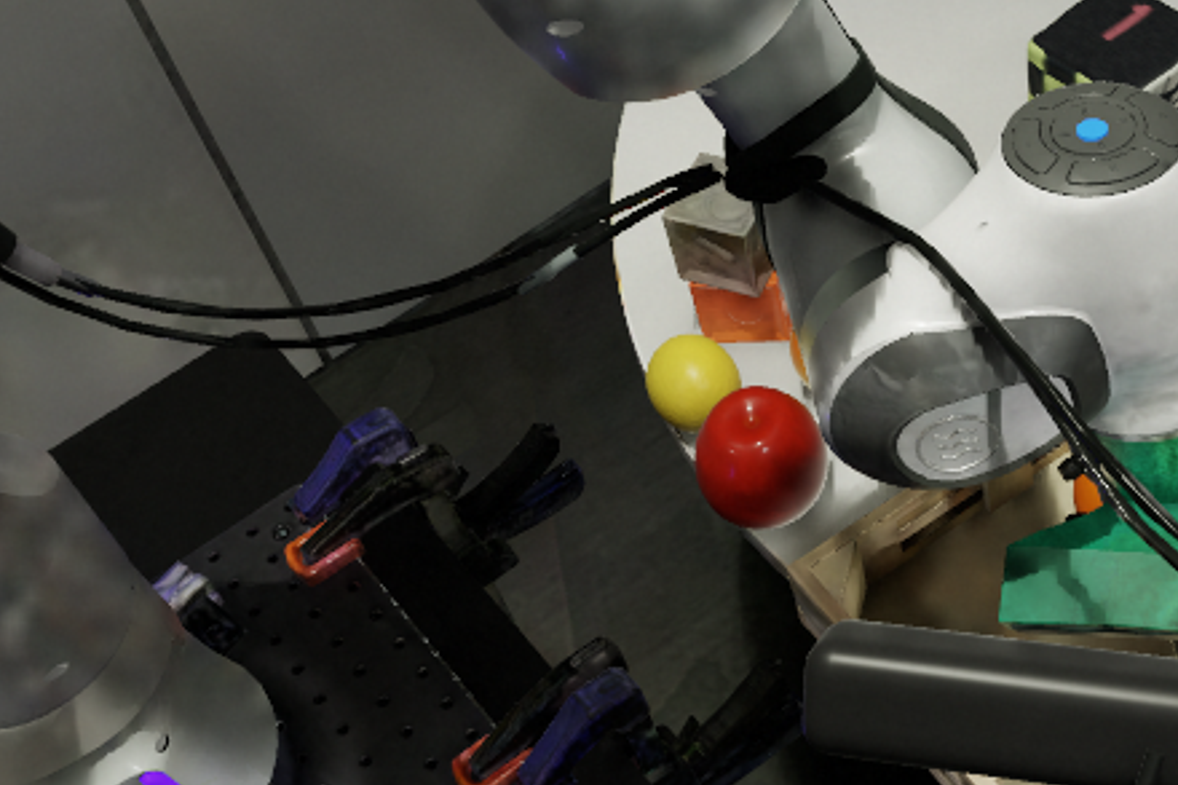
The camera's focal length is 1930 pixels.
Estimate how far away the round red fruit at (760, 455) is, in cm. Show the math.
Real size ~ 8.0 cm
Edge pixels: (760, 385), (760, 529)
Size in the image = 529 - 385 = 144 px
Depth = focal length * real size / size in the image = 1930 * 8.0 / 144 = 107.2 cm
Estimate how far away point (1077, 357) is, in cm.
73.3
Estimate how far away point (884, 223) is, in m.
0.74
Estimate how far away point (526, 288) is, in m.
0.87
